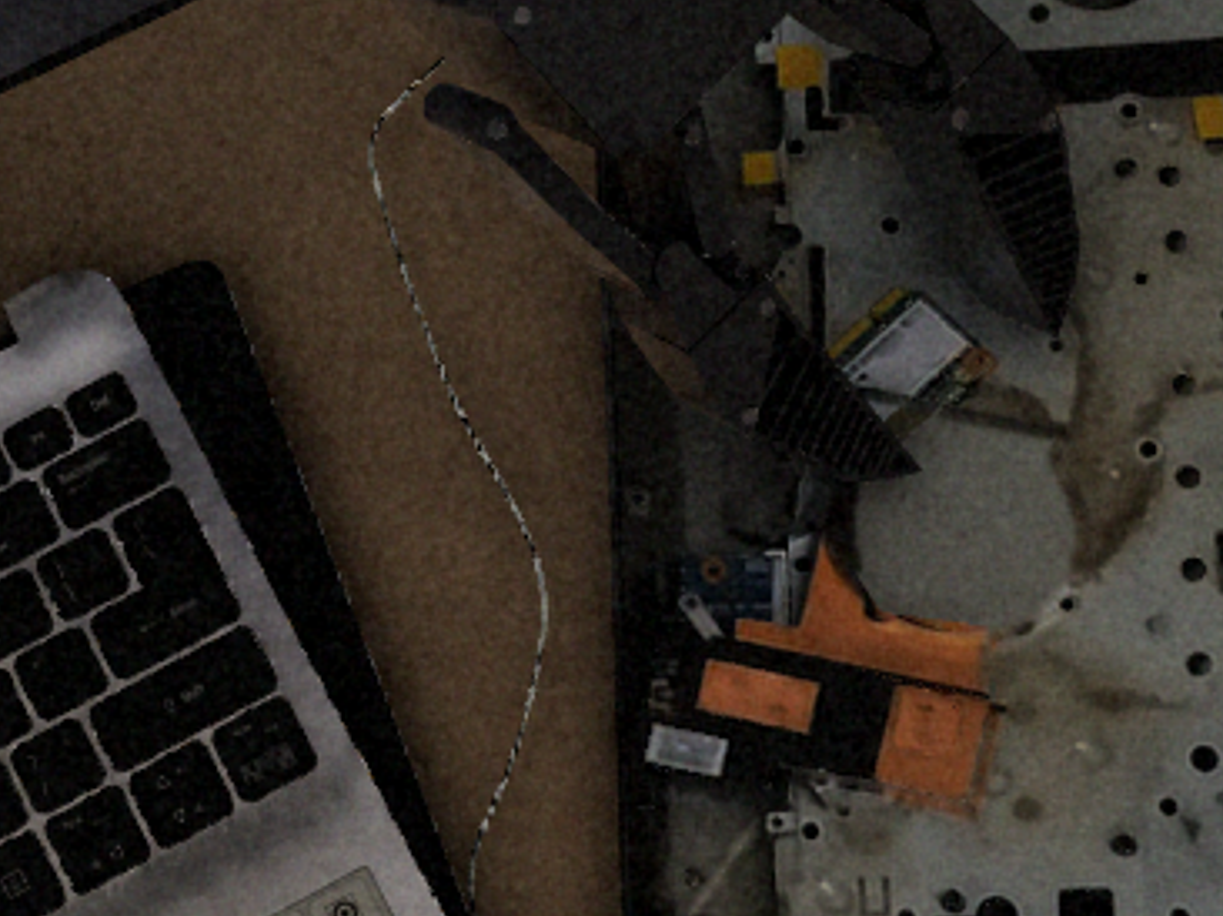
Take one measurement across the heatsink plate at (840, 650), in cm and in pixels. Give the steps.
Actual span: about 6.7 cm
Opposite edges: (669, 654), (988, 674)
Span in the image = sqrt((988 - 669)^2 + (674 - 654)^2) = 320 px
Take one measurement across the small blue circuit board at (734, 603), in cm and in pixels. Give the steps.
Actual span: about 2.7 cm
Opposite edges: (661, 603), (787, 603)
Span in the image = 787 - 661 = 126 px
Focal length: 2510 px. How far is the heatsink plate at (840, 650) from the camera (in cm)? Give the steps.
Depth = focal length * actual span / span in the image = 2510 * 6.7 / 320 = 52.6 cm
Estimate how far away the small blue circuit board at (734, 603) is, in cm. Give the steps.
Depth = focal length * actual span / span in the image = 2510 * 2.7 / 126 = 53.8 cm
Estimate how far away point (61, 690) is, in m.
0.55
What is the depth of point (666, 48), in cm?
44.7
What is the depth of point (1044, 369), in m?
0.54
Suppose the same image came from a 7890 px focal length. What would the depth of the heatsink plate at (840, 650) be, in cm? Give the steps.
Depth = focal length * actual span / span in the image = 7890 * 6.7 / 320 = 165.2 cm
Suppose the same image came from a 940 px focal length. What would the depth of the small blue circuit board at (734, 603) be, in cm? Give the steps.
Depth = focal length * actual span / span in the image = 940 * 2.7 / 126 = 20.1 cm
